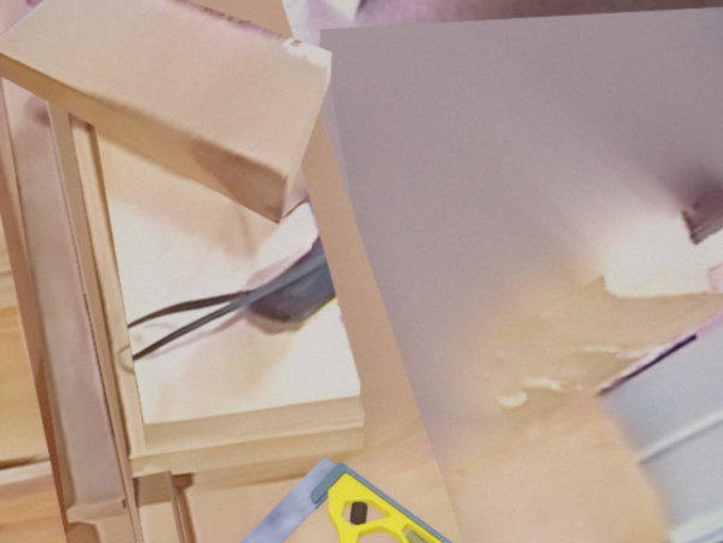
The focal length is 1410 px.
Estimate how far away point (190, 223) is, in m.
1.169
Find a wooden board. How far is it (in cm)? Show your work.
Position in the image: (119, 58)
Endpoints: (3, 30), (309, 139)
Size in the image = sqrt((309 - 3)^2 + (139 - 30)^2) = 325 px
Physical size ≈ 29.6 cm
Distance from the camera = focal length * physical size / size in the image = 1410 * 29.6 / 325 = 128.4 cm
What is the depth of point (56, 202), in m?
1.330
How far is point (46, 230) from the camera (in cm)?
130.9
